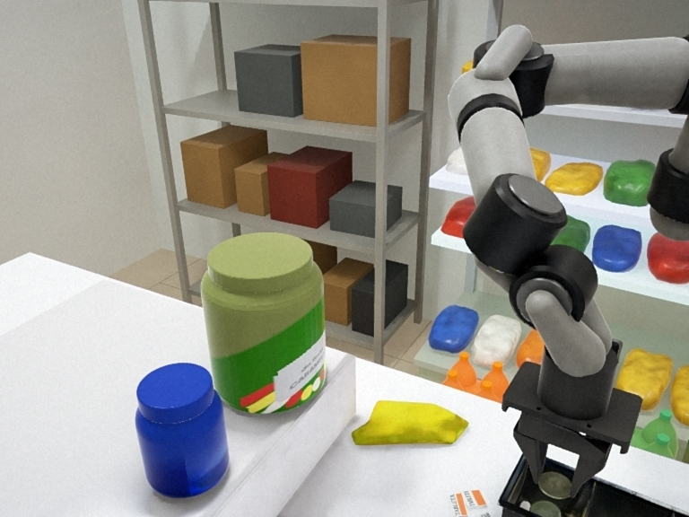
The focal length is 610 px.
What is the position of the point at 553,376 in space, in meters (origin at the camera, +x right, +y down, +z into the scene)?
(0.167, 0.094, 0.488)

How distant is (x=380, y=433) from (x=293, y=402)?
13.5 centimetres

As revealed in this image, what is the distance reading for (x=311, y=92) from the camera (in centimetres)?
217.9

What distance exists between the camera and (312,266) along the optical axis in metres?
0.584

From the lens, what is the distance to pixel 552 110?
5.816 ft

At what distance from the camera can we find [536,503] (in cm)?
59.6

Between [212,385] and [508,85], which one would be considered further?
[508,85]

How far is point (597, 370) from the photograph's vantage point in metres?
0.469

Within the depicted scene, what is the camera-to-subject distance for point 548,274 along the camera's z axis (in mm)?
457

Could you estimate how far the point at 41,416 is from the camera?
0.601 metres

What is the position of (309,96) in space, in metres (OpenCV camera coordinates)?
(-0.124, -0.581, 2.188)

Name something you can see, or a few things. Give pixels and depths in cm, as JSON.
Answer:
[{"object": "blue container", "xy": [191, 454], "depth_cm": 48.5}]

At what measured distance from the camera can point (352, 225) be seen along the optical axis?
2.321m

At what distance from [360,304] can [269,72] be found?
94.6 cm

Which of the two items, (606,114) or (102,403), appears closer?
(102,403)

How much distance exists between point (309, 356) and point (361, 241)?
5.571ft

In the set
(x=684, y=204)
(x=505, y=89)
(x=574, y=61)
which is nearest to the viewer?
(x=505, y=89)

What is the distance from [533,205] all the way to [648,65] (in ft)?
1.103
